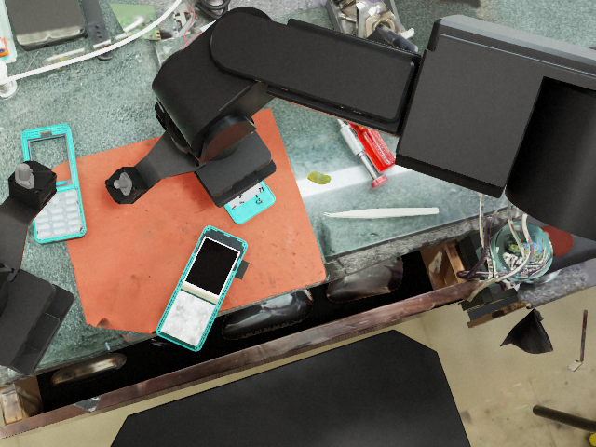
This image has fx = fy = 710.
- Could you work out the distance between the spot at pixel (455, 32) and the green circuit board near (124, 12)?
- Somewhere around 47.1 cm.
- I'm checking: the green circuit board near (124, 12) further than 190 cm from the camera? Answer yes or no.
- No.
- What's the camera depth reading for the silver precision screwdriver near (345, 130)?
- It's roughly 78.5 cm from the lens.
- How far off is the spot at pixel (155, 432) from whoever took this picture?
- I'd estimate 119.0 cm.
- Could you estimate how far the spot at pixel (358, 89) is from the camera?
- Around 48.8 cm.
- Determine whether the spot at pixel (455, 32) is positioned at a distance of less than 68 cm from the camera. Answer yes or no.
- Yes.
